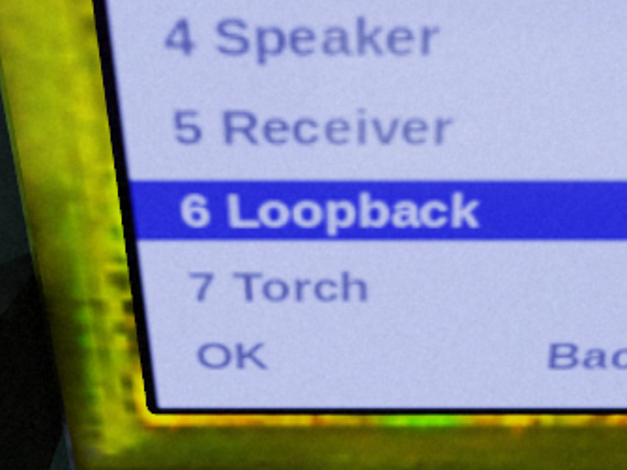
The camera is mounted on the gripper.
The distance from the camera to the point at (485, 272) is 0.08 m.
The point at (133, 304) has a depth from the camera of 0.08 m.
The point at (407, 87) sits 0.07 m from the camera.
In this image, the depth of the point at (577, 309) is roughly 0.08 m.
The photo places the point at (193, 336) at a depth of 0.08 m.
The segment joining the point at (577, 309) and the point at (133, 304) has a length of 0.03 m.
